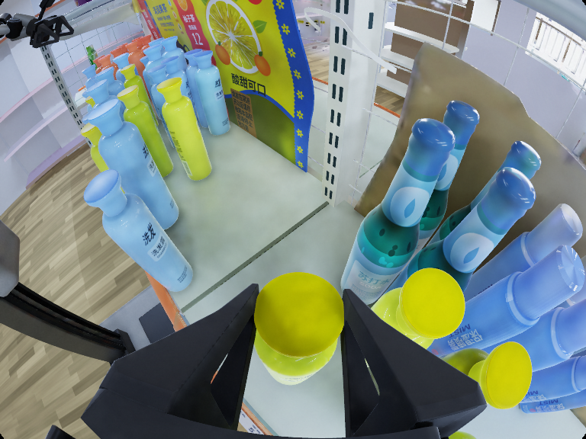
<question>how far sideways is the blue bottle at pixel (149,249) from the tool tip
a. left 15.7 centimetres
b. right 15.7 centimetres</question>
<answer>a</answer>
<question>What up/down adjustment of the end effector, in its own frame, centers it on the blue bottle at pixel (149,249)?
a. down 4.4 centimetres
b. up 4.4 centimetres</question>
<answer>a</answer>
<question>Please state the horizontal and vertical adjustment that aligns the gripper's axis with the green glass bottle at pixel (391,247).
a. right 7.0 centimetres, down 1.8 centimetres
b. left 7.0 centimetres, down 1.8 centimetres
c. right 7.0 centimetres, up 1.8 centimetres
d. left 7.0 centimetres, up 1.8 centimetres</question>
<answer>a</answer>
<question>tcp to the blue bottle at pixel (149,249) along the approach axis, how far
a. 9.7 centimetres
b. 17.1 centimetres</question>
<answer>a</answer>
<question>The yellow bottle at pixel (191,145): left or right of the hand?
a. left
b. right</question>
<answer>a</answer>
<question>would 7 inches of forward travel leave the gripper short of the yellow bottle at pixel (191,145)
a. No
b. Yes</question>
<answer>b</answer>
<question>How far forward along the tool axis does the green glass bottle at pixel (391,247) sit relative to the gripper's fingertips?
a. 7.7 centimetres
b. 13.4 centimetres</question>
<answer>a</answer>
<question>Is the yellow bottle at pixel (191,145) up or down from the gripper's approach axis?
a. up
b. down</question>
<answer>a</answer>
